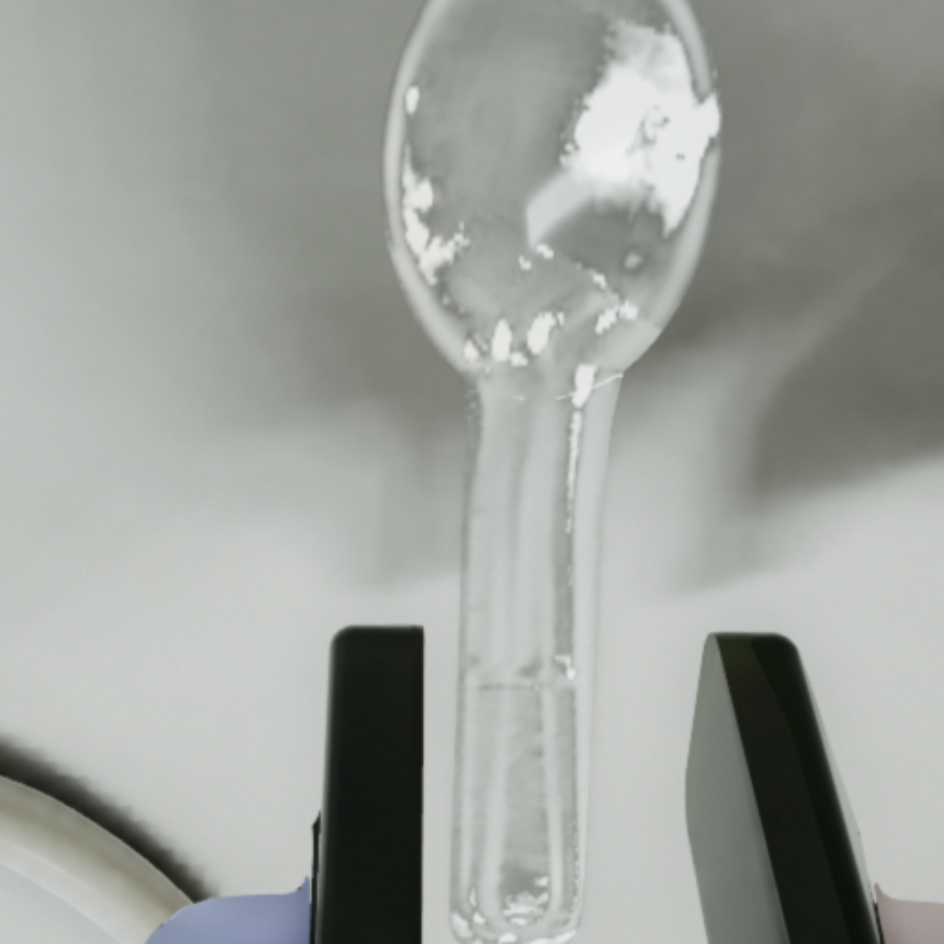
Q1. Are you pointing at the clear plastic spoon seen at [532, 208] closely enough that the miss is under 0.64 in? Yes or no?
A1. no

Q2. Are you pointing at the coiled power cable closely enough that the miss is under 1 in? Yes or no?
A2. no

Q3. How much distance separates the camera from the clear plastic spoon? A rough figure will do. Use a full sentence.
A3. The depth of the clear plastic spoon is 5 in.

